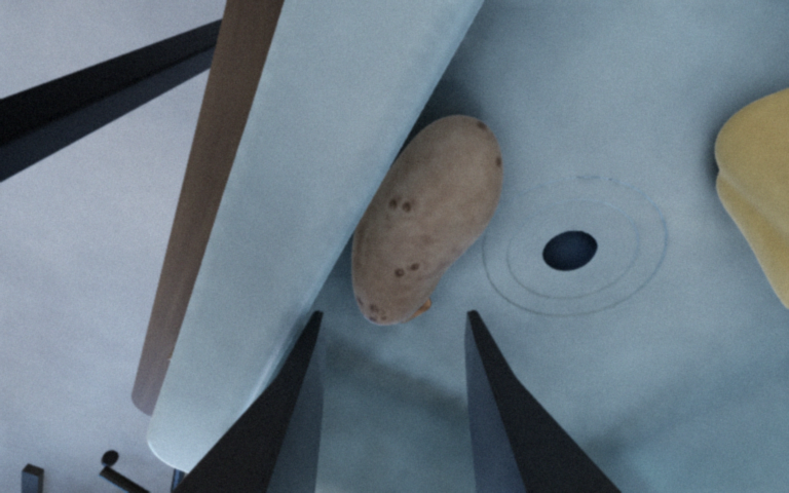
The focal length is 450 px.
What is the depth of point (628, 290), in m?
0.17
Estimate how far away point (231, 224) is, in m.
0.10
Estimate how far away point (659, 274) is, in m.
0.16
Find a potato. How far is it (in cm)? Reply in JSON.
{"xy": [422, 229], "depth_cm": 11.9}
